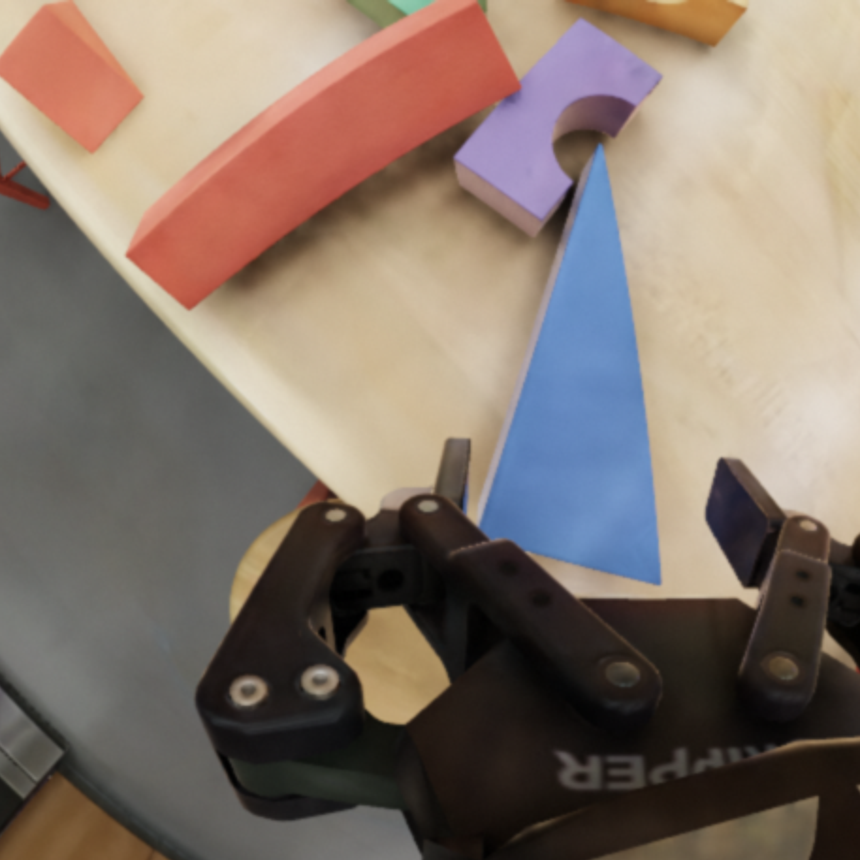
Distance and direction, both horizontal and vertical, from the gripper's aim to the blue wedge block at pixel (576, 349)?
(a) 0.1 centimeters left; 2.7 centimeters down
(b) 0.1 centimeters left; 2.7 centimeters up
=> (b)
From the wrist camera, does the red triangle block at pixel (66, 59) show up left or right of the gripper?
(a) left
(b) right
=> (a)
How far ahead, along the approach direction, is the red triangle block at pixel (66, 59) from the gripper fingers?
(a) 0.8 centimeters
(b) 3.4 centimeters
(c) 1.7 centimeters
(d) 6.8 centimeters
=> (d)
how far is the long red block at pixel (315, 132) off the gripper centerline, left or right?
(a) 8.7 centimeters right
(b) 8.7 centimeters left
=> (b)
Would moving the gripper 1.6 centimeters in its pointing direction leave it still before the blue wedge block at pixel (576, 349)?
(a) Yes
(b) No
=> (a)
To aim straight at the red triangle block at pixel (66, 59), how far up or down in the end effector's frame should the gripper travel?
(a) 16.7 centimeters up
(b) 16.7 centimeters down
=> (a)
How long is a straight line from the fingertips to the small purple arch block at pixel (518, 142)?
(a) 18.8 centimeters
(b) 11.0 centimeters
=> (b)
